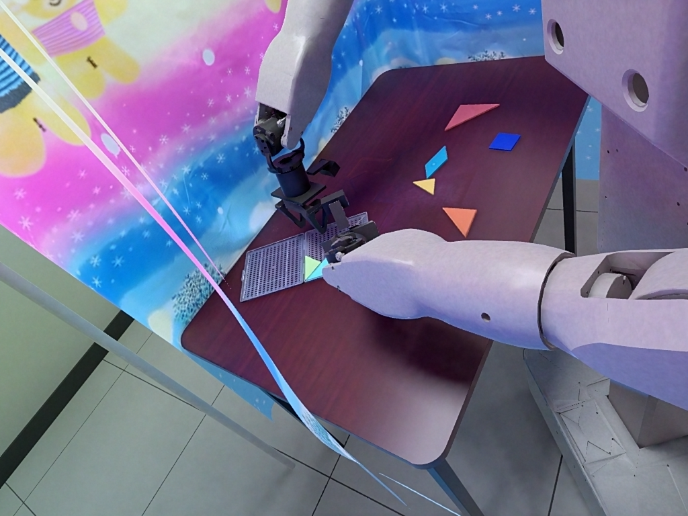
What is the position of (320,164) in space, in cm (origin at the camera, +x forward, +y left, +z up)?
(90.3, 4.7, 19.0)

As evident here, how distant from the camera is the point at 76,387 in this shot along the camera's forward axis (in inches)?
81.76

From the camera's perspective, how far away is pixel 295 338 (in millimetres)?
810

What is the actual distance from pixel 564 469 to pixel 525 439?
4.59 inches

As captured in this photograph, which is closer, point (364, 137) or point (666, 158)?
point (666, 158)

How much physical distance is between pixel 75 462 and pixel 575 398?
1.88 metres

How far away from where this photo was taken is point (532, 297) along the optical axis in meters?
0.39

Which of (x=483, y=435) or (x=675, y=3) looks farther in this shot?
(x=483, y=435)

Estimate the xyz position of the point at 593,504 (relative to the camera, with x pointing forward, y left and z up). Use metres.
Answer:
(0.955, -0.539, -0.533)

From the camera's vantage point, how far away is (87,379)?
2.11 metres

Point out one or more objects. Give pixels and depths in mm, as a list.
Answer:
- perforated tray (303, 242): 968 mm
- orange triangle (462, 222): 831 mm
- large pink triangle (461, 115): 1045 mm
- dark blue square (506, 140): 929 mm

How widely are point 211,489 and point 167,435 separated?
0.33m

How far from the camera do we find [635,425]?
88.8cm

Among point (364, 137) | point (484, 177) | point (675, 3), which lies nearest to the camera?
point (675, 3)

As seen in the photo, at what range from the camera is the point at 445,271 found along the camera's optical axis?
46.8 centimetres

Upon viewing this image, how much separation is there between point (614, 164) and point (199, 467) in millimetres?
1590

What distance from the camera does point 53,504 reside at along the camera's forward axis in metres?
1.72

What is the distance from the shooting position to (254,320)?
2.882 feet
